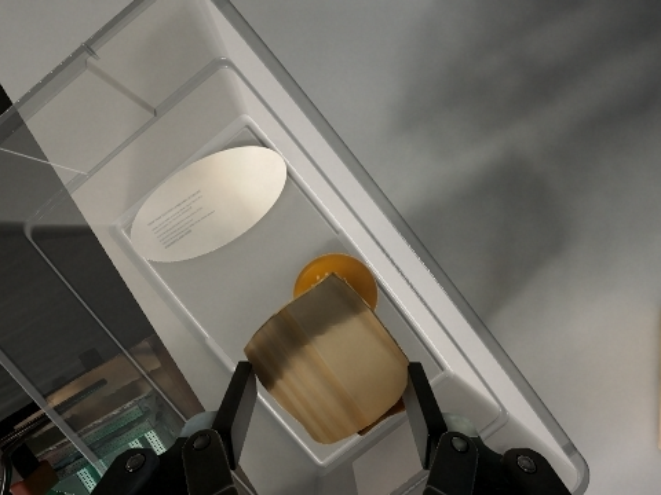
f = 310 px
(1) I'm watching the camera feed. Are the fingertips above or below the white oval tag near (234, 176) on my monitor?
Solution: below
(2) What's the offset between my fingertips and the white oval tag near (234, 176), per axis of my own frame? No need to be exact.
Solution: left: 0.08 m / up: 0.08 m / forward: 0.13 m
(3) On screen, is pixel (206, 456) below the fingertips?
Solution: yes
